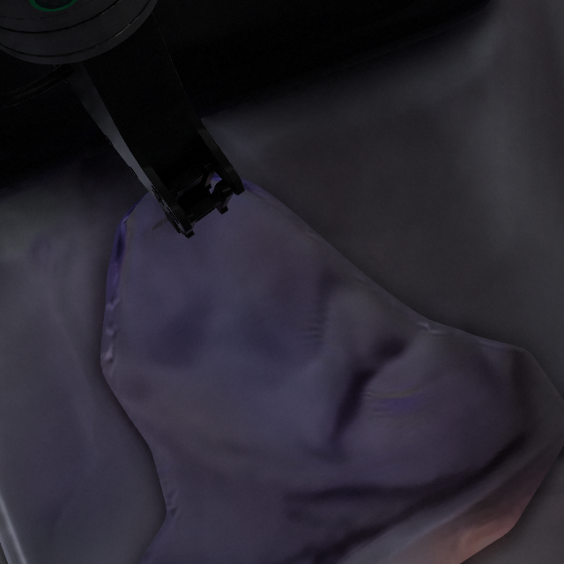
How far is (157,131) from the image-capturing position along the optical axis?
41.8 centimetres

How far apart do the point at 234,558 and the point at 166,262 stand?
0.12 meters

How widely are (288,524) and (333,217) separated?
0.14m

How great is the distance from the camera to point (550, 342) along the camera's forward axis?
0.52 meters

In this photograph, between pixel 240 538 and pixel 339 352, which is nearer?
pixel 240 538

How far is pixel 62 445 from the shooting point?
0.48m

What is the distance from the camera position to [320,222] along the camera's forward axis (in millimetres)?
540

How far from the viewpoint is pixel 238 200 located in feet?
1.72

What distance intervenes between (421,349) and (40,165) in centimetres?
16.6

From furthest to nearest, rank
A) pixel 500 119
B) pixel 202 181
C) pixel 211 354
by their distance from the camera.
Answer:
pixel 500 119 → pixel 211 354 → pixel 202 181

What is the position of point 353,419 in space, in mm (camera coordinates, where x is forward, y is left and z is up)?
(489, -27, -52)

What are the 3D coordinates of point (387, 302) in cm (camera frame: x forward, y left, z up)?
(51.7, -4.2, -0.8)

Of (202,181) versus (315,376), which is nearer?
(202,181)

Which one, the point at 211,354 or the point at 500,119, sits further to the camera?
the point at 500,119

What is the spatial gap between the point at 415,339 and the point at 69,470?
142mm

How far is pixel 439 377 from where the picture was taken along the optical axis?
1.651ft

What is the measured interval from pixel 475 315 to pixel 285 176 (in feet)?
0.33

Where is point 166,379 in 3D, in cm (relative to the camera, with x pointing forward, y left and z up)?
(48.7, 4.3, -3.7)

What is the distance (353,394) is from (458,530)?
0.209 feet

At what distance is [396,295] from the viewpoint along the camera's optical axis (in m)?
0.53

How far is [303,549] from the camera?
18.24 inches

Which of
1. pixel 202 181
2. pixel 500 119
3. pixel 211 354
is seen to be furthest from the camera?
pixel 500 119

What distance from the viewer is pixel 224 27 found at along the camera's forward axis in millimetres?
581
